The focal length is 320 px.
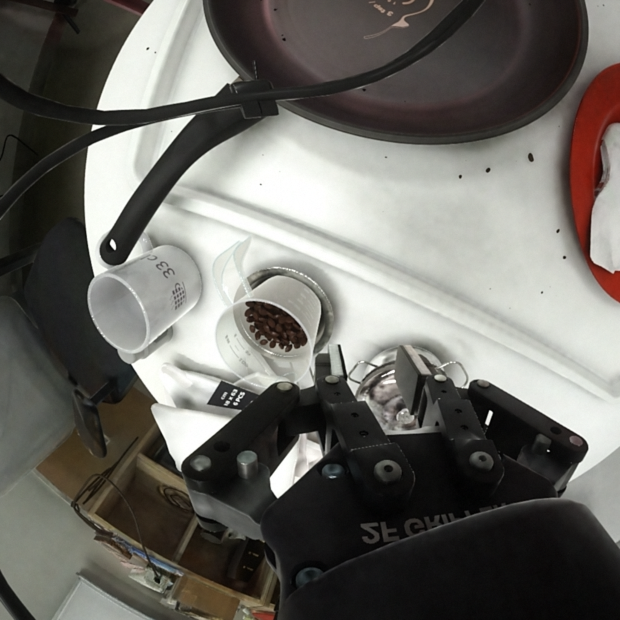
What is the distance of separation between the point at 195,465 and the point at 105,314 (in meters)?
0.28

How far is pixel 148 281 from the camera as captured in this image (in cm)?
25.4

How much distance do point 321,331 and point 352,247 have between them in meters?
0.09

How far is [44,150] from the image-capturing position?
106.1 cm

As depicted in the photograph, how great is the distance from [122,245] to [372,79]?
23.0 cm

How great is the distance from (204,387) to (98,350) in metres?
0.61

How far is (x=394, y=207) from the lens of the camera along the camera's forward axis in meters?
0.26

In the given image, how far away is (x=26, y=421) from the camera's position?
683 millimetres

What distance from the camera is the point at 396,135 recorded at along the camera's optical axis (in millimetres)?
184

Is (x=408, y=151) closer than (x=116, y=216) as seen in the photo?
Yes

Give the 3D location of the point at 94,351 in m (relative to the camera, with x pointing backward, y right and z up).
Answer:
(-0.749, -0.611, -0.118)

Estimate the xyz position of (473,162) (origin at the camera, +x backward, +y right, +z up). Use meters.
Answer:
(-0.226, 0.140, 0.126)

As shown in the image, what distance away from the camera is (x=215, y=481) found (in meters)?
0.07

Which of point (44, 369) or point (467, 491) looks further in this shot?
point (44, 369)

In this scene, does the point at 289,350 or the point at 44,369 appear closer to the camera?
the point at 289,350

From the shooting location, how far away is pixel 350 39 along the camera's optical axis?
197 mm

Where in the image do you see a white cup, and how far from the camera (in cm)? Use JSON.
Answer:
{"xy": [173, 279], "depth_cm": 28.4}

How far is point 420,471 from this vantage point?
76 mm
